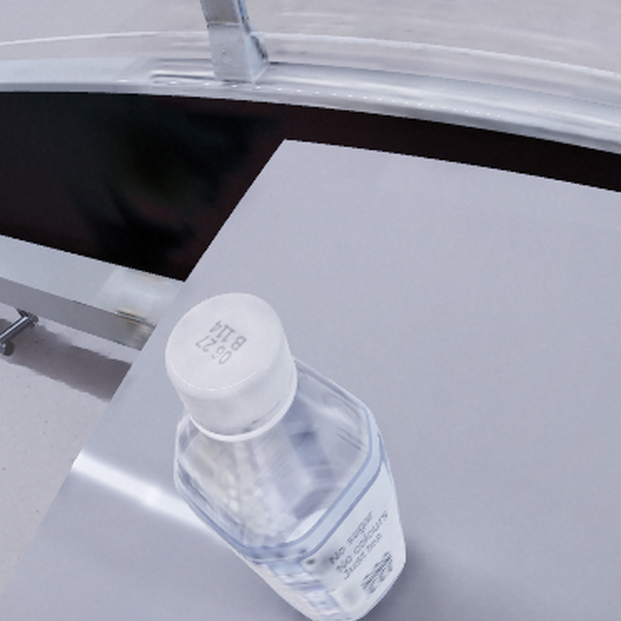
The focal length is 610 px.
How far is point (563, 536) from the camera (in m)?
0.287
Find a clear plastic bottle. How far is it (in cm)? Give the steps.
Position in the image: (334, 503)
Opposite edges: (234, 552), (372, 414)
Size in pixels = √((372 − 234)² + (552 − 414)²) = 195 px
True size ≈ 5.8 cm
Depth = focal length × true size / size in pixels = 610 × 5.8 / 195 = 18.1 cm
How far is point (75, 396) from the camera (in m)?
1.419
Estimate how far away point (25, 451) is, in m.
1.326
